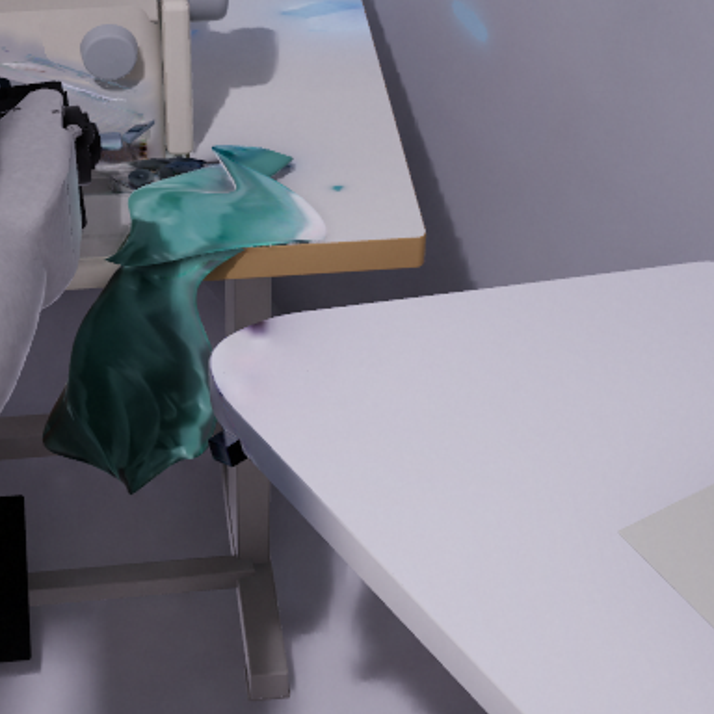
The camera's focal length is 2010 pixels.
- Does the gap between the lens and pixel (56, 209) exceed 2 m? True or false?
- False.
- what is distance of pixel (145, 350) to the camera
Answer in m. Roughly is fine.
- About 1.8 m from the camera.
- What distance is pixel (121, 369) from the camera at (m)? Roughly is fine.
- It's 1.8 m away.
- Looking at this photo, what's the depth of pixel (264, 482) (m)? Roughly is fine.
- It's about 2.3 m away.
